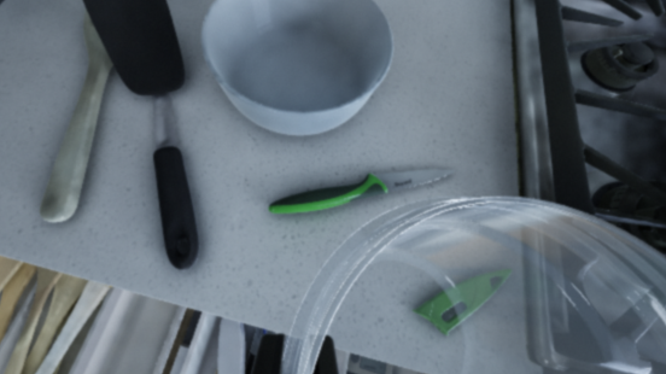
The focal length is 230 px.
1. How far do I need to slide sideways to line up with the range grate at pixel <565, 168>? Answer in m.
Right 0.251 meters
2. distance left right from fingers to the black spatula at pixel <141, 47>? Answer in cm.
Left 17.0 centimeters
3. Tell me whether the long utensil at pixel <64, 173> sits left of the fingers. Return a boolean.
True
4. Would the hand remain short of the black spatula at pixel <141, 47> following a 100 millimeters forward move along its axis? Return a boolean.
True
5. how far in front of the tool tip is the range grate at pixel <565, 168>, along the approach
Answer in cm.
15.6 centimeters
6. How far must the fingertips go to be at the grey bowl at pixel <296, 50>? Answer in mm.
303 millimeters
